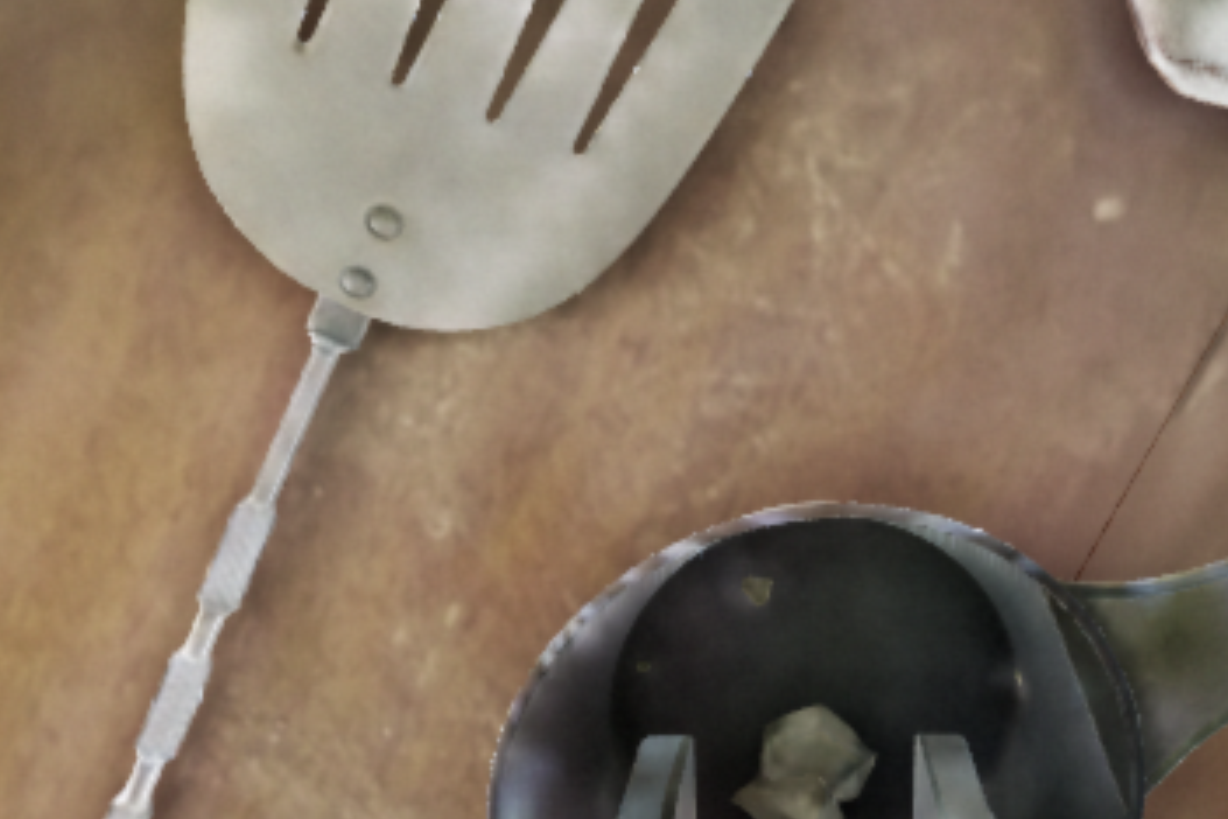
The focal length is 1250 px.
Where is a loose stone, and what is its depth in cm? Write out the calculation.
Location: (820, 747)
Edge pixels: (762, 732), (874, 766)
Size in the image = √((874 - 762)² + (766 - 732)²) = 117 px
Real size ≈ 1.8 cm
Depth = focal length · real size / size in the image = 1250 · 1.8 / 117 = 19.2 cm
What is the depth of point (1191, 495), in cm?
19.9
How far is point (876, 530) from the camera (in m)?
0.20
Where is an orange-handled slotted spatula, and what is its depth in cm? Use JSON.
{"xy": [299, 134], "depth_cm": 17.3}
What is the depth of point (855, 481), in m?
0.20
